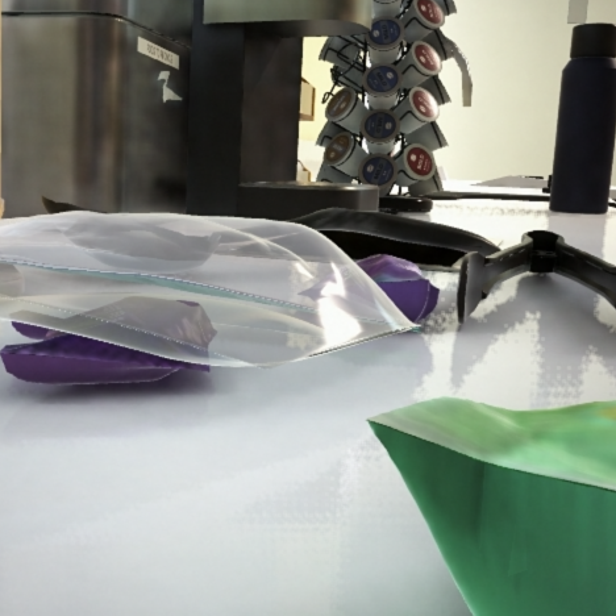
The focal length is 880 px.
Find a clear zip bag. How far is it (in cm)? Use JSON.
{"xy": [179, 275], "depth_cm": 22.5}
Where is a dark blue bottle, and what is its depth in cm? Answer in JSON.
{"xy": [582, 182], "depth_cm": 130.3}
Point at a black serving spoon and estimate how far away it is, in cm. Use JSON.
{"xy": [445, 234], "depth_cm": 53.0}
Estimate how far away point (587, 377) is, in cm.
27.4
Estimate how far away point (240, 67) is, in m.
0.92
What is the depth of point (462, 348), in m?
0.31
